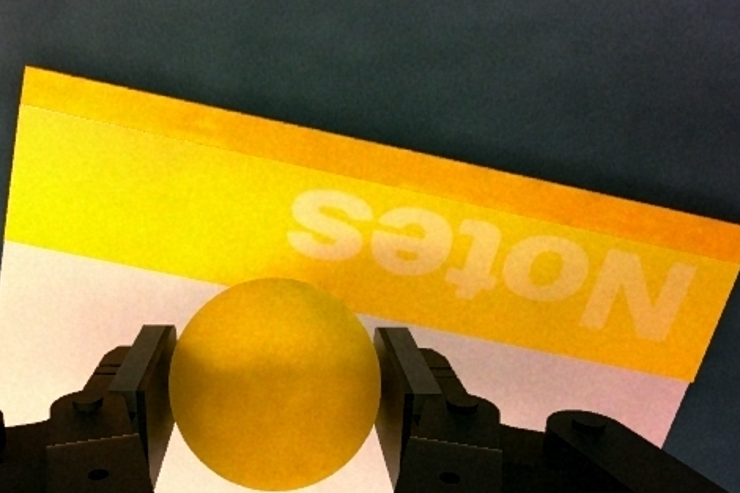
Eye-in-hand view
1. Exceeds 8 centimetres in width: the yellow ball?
No.
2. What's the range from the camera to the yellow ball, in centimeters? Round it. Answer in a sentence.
The depth is 13 centimetres.
